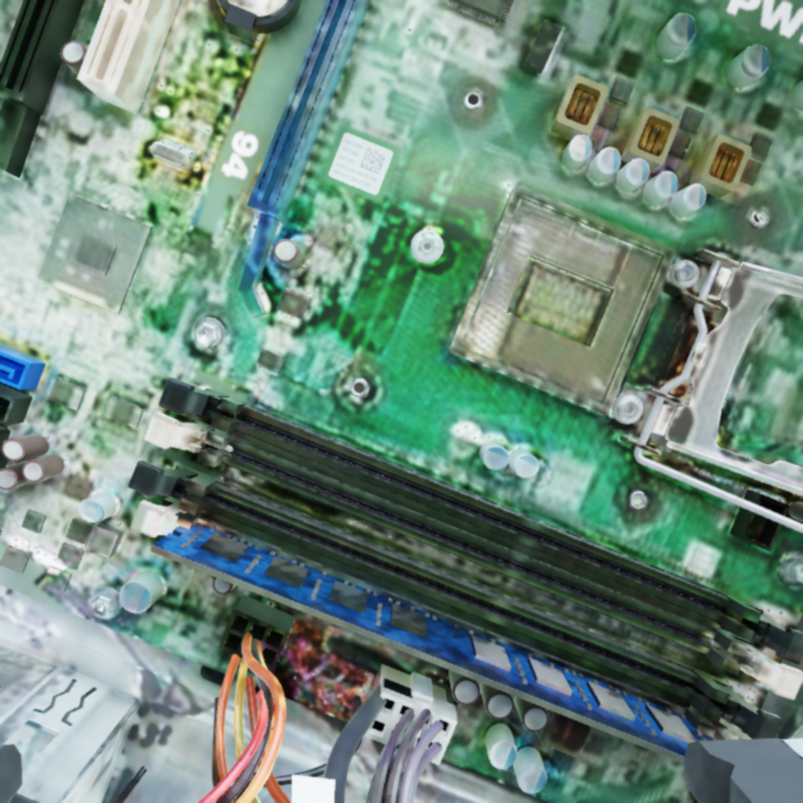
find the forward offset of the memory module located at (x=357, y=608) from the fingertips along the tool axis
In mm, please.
That'd be 75 millimeters.

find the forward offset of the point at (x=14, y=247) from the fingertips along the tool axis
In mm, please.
That'd be 102 millimeters.

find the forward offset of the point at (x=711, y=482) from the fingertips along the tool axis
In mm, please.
That'd be 96 millimeters.

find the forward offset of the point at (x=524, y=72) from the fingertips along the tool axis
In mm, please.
That'd be 97 millimeters.

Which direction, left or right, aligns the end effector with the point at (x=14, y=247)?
That's left.

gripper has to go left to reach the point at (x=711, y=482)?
no

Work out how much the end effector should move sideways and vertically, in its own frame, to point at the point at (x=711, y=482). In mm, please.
It's 86 millimeters to the right and 21 millimeters up.

